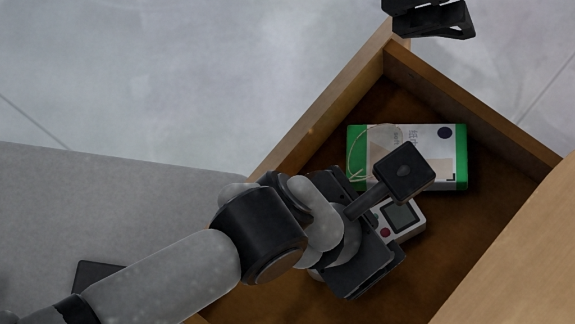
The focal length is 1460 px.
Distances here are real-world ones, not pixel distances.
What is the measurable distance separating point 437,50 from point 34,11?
1.763 ft

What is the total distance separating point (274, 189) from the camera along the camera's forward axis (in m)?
1.200

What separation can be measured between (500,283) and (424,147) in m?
0.195

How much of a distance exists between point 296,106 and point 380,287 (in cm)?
49.2

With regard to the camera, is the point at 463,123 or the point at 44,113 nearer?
the point at 463,123

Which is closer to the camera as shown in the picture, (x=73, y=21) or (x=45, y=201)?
(x=45, y=201)

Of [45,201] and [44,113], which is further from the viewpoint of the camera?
[44,113]

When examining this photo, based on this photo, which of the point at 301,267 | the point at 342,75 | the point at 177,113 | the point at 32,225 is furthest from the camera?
the point at 177,113

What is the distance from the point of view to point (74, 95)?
6.221 feet

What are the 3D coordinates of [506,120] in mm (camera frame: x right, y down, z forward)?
(212, -40, 1412)

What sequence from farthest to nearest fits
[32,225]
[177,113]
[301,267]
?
[177,113] → [32,225] → [301,267]

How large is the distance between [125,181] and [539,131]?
538 millimetres

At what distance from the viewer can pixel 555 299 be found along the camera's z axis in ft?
4.248

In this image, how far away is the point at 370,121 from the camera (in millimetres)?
1488

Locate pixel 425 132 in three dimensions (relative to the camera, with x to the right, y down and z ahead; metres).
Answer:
(0.138, -0.029, 1.452)

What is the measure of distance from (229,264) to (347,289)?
0.201 m

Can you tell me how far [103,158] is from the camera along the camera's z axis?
1.665m

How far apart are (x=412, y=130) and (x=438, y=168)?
50mm

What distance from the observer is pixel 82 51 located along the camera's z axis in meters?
1.918

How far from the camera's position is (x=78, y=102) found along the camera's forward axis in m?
1.892

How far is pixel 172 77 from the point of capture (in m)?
1.895

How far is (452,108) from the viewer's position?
1447 millimetres

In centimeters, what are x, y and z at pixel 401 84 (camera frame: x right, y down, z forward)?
(11.7, -7.9, 149.2)
